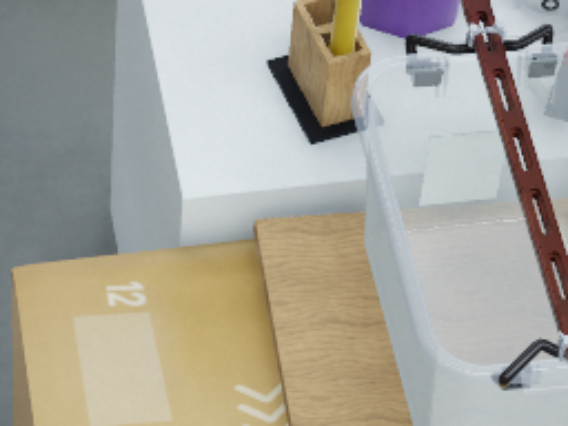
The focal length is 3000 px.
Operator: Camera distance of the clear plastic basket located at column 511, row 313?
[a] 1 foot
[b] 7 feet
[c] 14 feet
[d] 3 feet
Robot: [b] 7 feet
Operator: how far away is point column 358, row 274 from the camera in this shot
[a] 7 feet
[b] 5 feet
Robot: [a] 7 feet
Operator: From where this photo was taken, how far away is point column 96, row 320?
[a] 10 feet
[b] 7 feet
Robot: [b] 7 feet
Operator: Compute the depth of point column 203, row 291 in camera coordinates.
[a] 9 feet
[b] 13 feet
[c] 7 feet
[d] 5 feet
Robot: [c] 7 feet
